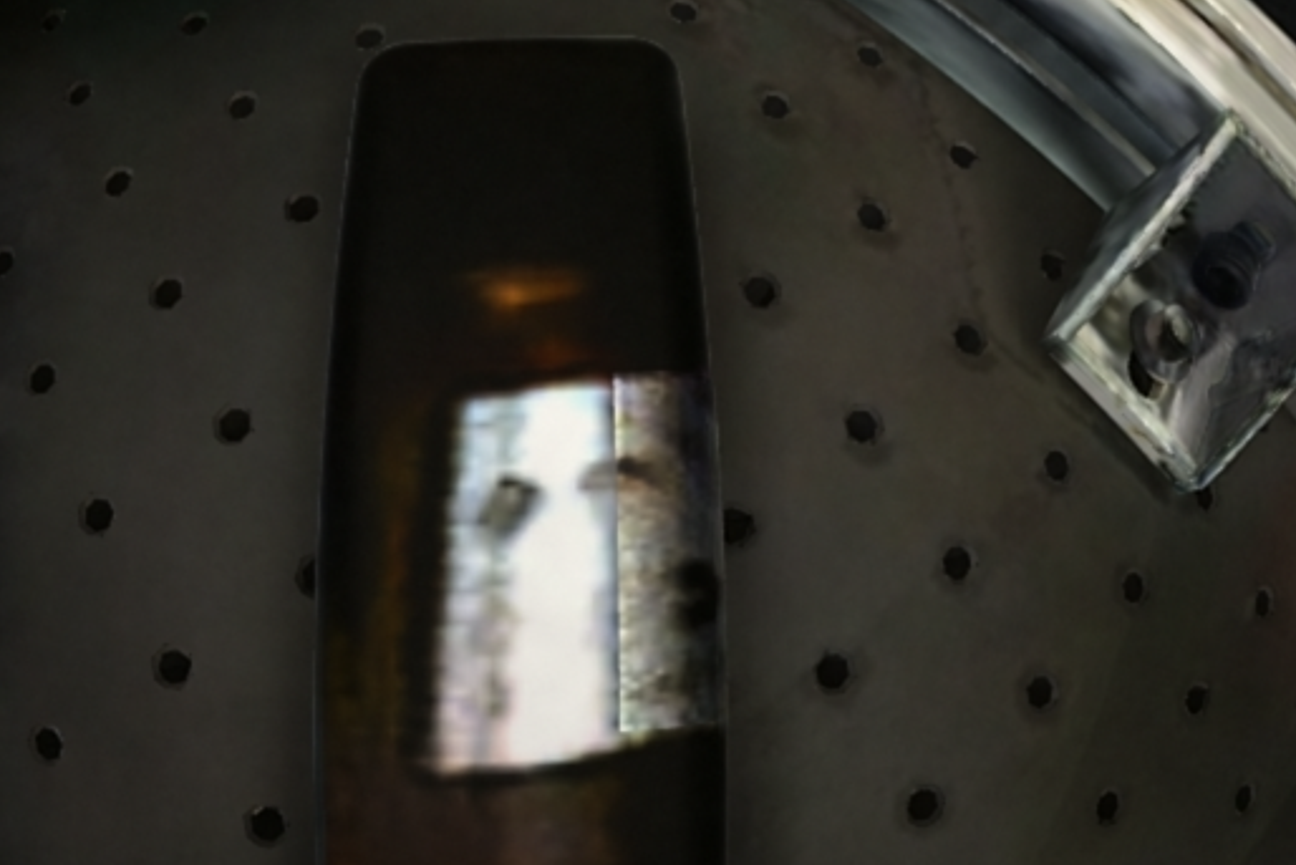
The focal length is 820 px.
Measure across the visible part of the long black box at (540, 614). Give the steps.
Real size ≈ 4.2 cm
Endpoints: (315, 614), (725, 614)
Size in the image = 725 - 315 = 410 px
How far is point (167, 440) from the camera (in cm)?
11.2
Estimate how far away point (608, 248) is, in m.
0.091
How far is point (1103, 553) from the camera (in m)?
0.108
